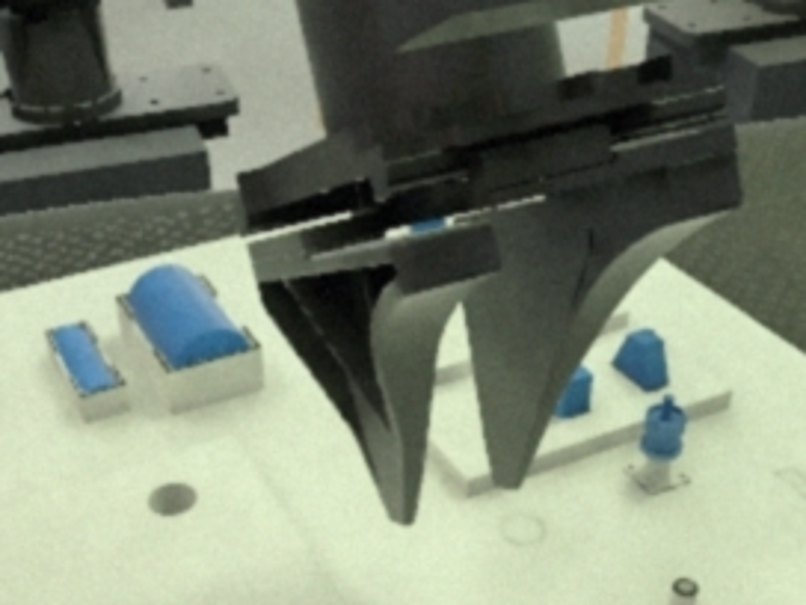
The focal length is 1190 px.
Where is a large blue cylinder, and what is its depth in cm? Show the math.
Pixel: (164, 306)
Edge pixels: (151, 345), (211, 296)
Size in the image = √((211 - 151)² + (345 - 296)²) = 77 px
True size ≈ 3.0 cm
Distance from the camera = focal length × true size / size in the image = 1190 × 3.0 / 77 = 46.4 cm
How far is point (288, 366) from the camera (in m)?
0.488
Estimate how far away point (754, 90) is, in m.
0.773
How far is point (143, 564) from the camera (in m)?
0.376
